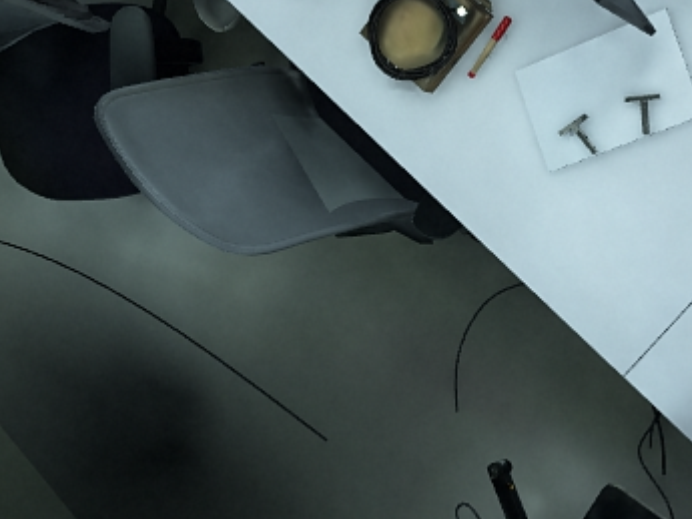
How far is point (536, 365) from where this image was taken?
3.008 m

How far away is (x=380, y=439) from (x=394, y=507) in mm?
186

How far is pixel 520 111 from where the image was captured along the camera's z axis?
219.1 centimetres

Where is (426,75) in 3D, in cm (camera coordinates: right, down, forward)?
(14.8, -34.1, 221.3)

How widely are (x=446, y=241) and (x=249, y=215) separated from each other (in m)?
0.944

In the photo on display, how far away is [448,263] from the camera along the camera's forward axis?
3.099m

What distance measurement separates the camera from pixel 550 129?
2160mm

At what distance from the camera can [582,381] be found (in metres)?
2.953

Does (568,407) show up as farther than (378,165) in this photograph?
Yes

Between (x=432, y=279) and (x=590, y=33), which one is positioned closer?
(x=590, y=33)

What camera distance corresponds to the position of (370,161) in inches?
106.10

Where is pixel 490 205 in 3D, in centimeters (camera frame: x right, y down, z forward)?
(27.0, -10.1, 223.8)

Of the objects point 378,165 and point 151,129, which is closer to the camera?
point 151,129

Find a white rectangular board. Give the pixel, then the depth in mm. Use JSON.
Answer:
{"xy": [636, 75], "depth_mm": 2074}

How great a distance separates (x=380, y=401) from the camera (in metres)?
3.237

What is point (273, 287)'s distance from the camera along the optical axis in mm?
3367

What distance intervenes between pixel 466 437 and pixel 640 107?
4.265 feet

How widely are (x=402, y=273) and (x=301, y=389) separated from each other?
0.461 meters
